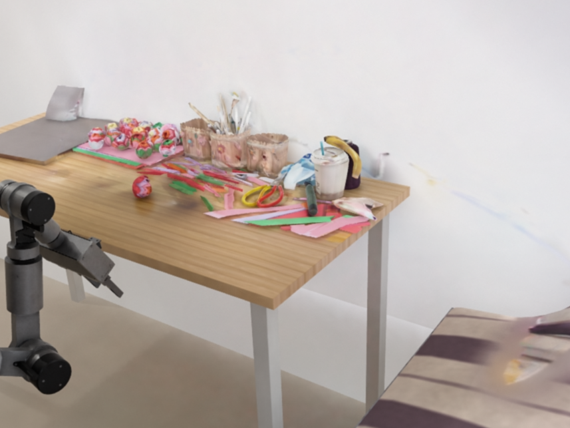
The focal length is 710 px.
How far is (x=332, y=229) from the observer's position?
157.7cm

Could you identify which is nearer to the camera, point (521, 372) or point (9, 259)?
point (9, 259)

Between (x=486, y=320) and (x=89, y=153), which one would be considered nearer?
(x=486, y=320)

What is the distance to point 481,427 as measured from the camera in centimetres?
132.8

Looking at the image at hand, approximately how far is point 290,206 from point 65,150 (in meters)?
0.787

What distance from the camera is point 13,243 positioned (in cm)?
113.6

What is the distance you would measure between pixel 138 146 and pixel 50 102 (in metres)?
0.525

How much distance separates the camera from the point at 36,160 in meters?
2.023

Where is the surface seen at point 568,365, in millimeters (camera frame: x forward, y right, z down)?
(1431, 560, 298)

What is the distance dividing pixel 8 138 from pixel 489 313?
152.7 centimetres

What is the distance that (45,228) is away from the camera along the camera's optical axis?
1199 millimetres

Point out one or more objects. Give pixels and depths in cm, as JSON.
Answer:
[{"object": "pinkish-brown container", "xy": [270, 145], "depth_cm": 184.5}, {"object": "banana", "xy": [345, 147], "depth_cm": 168.9}, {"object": "grey mat", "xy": [26, 140], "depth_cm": 218.1}]

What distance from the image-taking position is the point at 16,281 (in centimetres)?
114.3

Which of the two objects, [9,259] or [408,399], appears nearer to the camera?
[9,259]

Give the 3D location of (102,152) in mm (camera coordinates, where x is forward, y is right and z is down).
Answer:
(2070, -539, -182)

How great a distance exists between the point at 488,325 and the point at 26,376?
993 millimetres

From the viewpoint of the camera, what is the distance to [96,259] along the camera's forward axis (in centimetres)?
123.3

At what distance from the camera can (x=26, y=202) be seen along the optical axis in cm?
108.3
